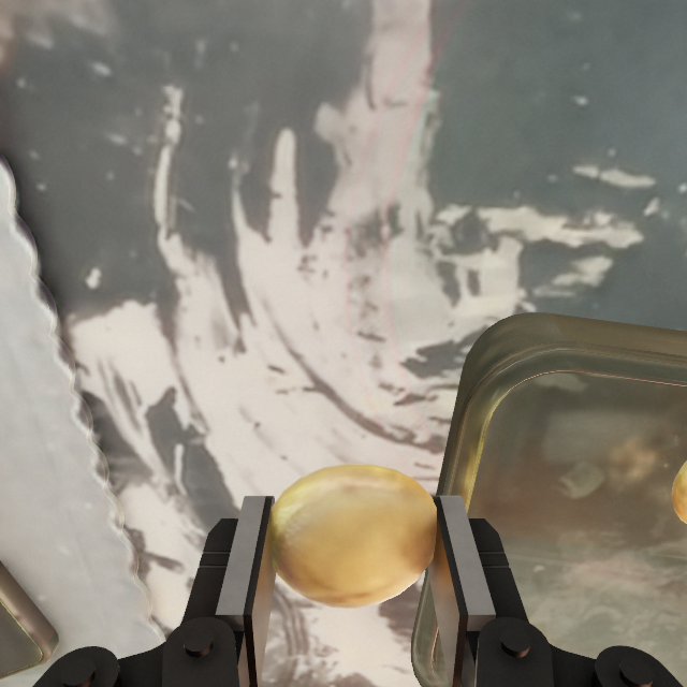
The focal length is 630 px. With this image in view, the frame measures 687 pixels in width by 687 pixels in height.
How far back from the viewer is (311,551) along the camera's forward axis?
0.14 m

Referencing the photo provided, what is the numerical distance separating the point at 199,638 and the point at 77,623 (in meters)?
0.23

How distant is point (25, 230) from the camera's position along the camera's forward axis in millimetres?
223

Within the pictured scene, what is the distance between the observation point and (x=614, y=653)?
4.12 inches

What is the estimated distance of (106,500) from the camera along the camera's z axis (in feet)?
0.87

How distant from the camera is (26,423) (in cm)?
25.2

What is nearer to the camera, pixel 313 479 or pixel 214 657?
pixel 214 657

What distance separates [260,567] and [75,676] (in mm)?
37

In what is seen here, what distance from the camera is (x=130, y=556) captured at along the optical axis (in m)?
0.28

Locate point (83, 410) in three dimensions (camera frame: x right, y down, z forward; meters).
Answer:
(-0.104, 0.027, 0.249)

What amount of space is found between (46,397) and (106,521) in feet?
0.20

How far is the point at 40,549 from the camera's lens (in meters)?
0.28

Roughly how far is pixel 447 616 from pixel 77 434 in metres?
0.18

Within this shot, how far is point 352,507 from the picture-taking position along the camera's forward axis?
5.26 inches

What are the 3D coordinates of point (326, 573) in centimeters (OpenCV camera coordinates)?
(-0.4, 5.1, 13.9)

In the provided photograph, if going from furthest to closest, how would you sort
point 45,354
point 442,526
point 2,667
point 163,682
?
1. point 2,667
2. point 45,354
3. point 442,526
4. point 163,682

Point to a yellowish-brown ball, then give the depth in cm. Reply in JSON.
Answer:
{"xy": [316, 528], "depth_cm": 13.5}

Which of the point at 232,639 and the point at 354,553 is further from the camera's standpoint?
the point at 354,553
